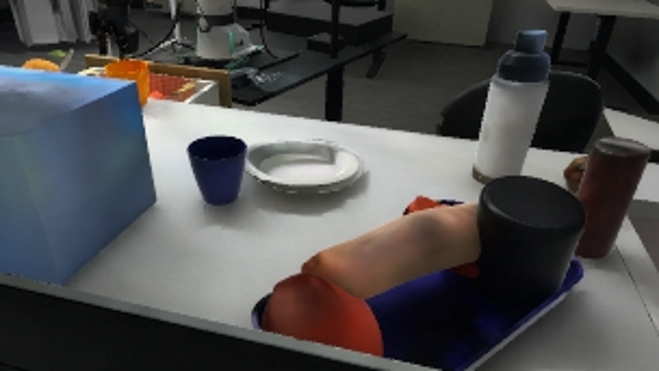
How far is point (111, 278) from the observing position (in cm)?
52.9

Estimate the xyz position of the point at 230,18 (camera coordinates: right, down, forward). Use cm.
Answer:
(-32.7, -55.5, 156.9)

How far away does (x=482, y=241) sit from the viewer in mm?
495

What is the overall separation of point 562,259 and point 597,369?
0.344 feet

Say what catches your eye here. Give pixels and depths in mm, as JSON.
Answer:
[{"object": "white bottle", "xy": [506, 157], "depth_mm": 709}, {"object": "blue cup", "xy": [215, 155], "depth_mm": 687}, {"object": "black cylinder", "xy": [532, 233], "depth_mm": 449}, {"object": "dark red cylinder", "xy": [608, 185], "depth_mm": 540}, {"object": "white plate", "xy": [267, 157], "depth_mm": 767}]

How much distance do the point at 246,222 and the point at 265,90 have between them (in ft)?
3.04

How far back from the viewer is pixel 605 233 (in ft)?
1.87

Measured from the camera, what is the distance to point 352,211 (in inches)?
26.25

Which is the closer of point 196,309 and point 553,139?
point 196,309

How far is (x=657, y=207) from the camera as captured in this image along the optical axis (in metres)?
0.73

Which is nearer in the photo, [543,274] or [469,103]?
[543,274]

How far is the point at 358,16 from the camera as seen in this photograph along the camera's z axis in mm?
2134

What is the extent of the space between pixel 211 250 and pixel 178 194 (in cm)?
14.7

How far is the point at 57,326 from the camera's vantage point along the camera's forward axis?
381 millimetres

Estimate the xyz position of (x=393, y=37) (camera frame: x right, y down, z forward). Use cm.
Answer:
(29.5, -68.6, 219.6)

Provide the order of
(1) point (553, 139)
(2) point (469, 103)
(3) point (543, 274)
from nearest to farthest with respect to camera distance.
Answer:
1. (3) point (543, 274)
2. (2) point (469, 103)
3. (1) point (553, 139)

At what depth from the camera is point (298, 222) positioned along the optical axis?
2.094 feet

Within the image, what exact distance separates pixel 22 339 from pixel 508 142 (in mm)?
628
